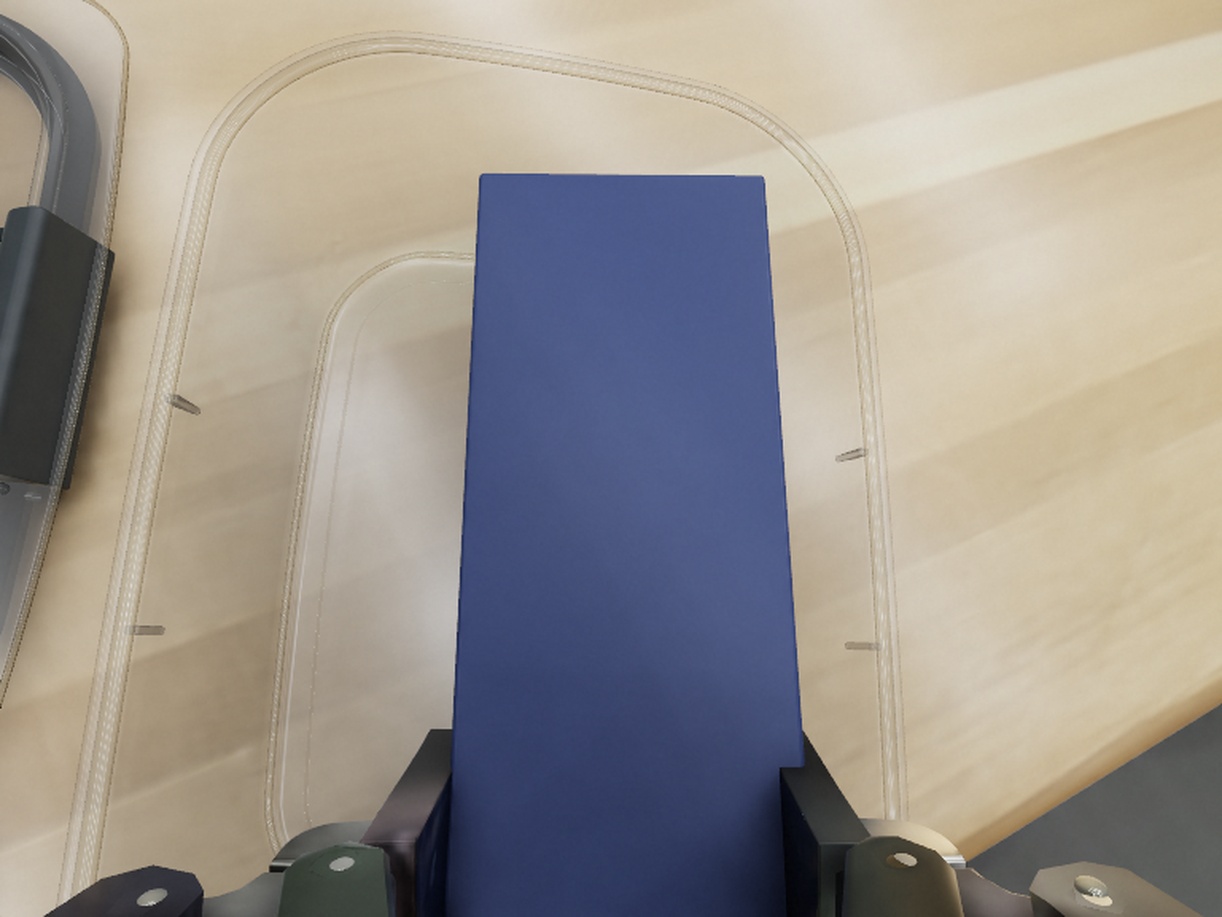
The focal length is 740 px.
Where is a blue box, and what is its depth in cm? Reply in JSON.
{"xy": [618, 387], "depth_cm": 12.8}
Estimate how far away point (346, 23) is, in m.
0.210
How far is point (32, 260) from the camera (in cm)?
15.4
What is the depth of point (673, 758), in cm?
11.2
